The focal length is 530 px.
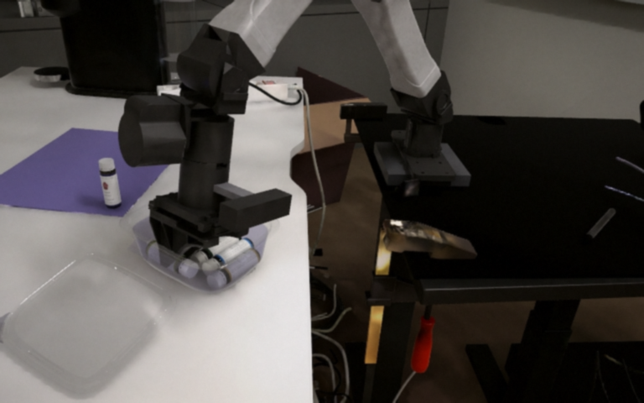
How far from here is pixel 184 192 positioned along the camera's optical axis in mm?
602

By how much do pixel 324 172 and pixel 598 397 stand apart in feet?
4.391

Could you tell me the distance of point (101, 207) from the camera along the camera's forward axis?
828 mm

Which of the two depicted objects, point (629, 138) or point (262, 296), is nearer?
point (262, 296)

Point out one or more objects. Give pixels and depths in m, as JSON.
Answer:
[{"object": "white bottle", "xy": [111, 192], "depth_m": 0.810}, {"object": "clear container", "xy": [104, 307], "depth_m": 0.578}, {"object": "grey cylinder", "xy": [605, 219], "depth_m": 0.795}]

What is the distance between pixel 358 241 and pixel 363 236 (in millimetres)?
47

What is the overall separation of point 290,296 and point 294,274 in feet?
0.152

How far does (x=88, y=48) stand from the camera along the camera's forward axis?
1.265m

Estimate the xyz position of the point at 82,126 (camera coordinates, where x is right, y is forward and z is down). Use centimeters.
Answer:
(-51.5, 113.1, -16.1)

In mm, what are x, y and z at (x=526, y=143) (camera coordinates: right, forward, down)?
(428, 1103, -120)

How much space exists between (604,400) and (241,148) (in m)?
1.086

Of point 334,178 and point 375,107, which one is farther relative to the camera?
point 334,178

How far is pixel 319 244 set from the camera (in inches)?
83.76

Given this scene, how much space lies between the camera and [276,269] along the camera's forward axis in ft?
2.342

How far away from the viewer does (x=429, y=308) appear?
0.778 metres

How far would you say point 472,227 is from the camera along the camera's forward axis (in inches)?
31.12

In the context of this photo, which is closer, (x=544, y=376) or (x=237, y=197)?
(x=237, y=197)

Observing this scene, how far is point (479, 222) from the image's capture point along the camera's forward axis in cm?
80.3
